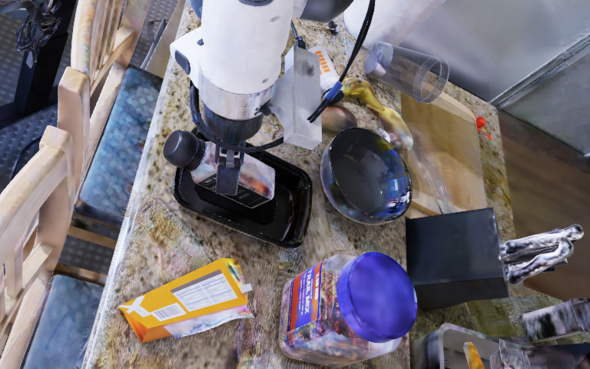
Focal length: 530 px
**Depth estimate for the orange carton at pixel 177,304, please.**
67.8cm

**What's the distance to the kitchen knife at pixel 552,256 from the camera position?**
90.7cm

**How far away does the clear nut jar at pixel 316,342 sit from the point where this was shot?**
69.4cm

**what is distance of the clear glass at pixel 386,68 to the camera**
110.1cm

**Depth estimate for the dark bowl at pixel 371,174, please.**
100.5cm

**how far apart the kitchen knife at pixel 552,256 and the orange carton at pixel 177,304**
63.2cm

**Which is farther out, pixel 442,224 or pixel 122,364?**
pixel 442,224

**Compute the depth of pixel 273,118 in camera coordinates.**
95.3cm

